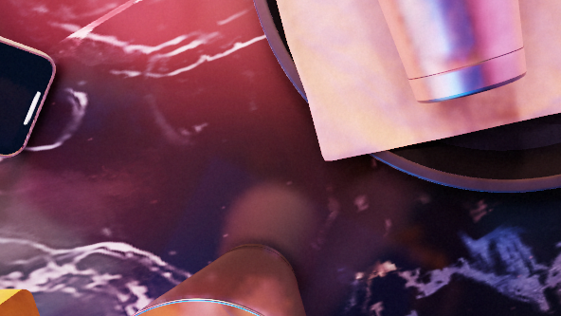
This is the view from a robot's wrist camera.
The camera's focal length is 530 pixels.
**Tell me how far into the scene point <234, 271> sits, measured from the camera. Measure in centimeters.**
About 24.1 centimeters.

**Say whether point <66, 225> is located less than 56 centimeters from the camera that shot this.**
Yes.

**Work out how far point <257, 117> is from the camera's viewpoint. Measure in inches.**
About 13.7 inches.

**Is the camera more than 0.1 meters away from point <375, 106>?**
Yes.

